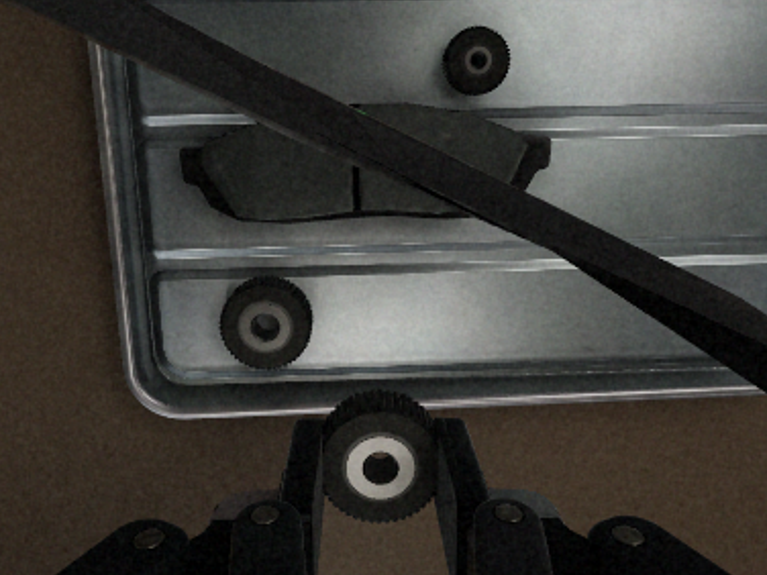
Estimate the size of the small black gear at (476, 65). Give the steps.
Physical size ≈ 2.0 cm
Edge pixels: (476, 27), (476, 95)
Size in the image = 95 − 27 = 68 px
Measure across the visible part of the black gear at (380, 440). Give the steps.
Physical size ≈ 3.2 cm
Edge pixels: (380, 389), (380, 524)
Size in the image = 524 − 389 = 135 px
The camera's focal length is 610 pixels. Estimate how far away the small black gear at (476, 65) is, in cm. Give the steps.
Depth = focal length × physical size ÷ size in the image = 610 × 2.0 ÷ 68 = 17.9 cm
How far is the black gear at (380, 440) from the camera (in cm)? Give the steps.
Depth = focal length × physical size ÷ size in the image = 610 × 3.2 ÷ 135 = 14.5 cm
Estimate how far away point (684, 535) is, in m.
0.244
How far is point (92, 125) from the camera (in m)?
0.204
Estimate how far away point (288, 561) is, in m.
0.096
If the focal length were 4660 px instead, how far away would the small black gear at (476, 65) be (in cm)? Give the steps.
Depth = focal length × physical size ÷ size in the image = 4660 × 2.0 ÷ 68 = 137.1 cm
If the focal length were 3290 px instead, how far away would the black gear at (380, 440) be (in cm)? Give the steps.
Depth = focal length × physical size ÷ size in the image = 3290 × 3.2 ÷ 135 = 78.0 cm
